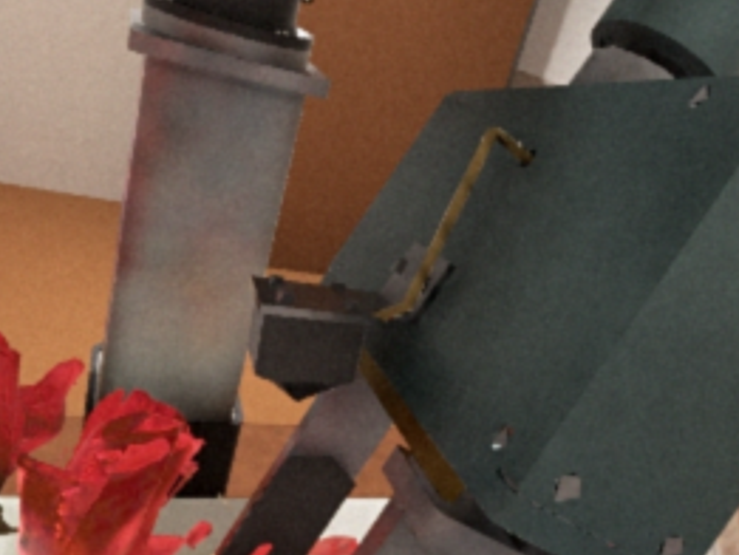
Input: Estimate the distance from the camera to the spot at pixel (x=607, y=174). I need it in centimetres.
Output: 12.4 cm
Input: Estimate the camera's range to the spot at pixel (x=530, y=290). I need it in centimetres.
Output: 12.5 cm
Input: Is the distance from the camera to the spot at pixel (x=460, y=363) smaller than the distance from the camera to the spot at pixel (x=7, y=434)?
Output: Yes
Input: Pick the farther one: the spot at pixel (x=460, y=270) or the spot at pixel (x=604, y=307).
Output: The spot at pixel (x=460, y=270)
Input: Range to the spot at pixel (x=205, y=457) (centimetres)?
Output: 66.6 cm
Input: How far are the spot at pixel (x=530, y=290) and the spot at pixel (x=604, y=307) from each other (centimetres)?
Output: 2.2 cm
